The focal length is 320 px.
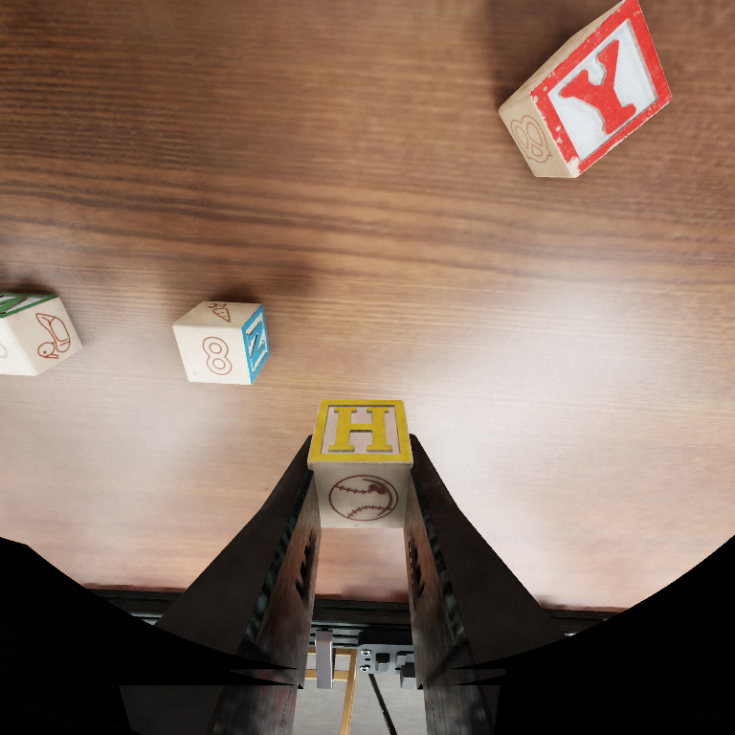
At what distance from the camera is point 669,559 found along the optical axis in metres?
0.269

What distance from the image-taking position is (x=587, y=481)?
0.223m

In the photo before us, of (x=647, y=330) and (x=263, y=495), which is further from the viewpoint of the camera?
(x=263, y=495)

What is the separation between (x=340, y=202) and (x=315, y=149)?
0.021m

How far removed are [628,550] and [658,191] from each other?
275mm

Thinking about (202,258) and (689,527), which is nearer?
(202,258)

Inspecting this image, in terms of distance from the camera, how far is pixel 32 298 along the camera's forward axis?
16.0 centimetres

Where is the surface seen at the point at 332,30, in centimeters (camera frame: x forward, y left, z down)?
(11.1, 1.2, -11.6)

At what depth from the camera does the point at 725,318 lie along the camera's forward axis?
0.160 metres

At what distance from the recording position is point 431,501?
0.078m

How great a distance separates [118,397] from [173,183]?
0.133 meters

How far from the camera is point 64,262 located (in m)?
0.154

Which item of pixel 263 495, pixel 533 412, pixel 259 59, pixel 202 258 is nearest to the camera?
pixel 259 59

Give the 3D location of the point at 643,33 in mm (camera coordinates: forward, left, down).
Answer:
(87, -75, -90)

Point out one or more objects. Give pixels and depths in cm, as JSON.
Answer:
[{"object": "white block", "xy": [354, 452], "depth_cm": 9.3}]

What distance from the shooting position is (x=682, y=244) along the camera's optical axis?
14.3cm

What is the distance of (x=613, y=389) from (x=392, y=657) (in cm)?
30.4

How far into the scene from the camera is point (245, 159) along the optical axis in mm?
131
